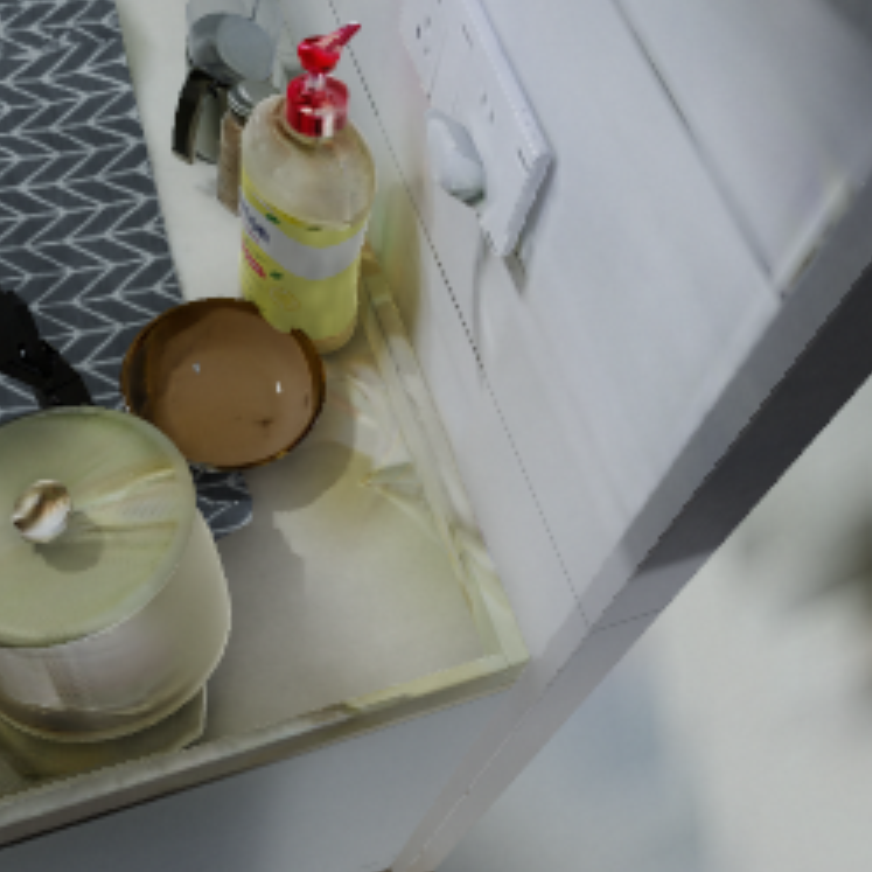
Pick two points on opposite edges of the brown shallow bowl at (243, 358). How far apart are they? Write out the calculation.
Actual size ~ 13.8 cm
Opposite edges: (156, 319), (298, 444)
Apparent size = sqrt((298 - 156)**2 + (444 - 319)**2) = 189 px
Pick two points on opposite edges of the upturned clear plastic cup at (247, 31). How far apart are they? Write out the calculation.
Actual size ~ 7.0 cm
Opposite edges: (185, 31), (282, 31)
Apparent size = 282 - 185 = 97 px
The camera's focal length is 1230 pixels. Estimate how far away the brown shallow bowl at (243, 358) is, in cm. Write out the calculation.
Distance = focal length * actual size / apparent size = 1230 * 13.8 / 189 = 89.8 cm
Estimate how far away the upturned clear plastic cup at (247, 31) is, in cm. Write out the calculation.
Distance = focal length * actual size / apparent size = 1230 * 7.0 / 97 = 88.8 cm
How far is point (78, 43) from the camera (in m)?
1.034
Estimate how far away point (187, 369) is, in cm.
89.2
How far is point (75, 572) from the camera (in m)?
0.597
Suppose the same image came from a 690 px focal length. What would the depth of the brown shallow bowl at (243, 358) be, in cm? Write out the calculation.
Distance = focal length * actual size / apparent size = 690 * 13.8 / 189 = 50.4 cm
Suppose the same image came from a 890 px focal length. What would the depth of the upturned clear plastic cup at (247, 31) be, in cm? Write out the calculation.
Distance = focal length * actual size / apparent size = 890 * 7.0 / 97 = 64.2 cm
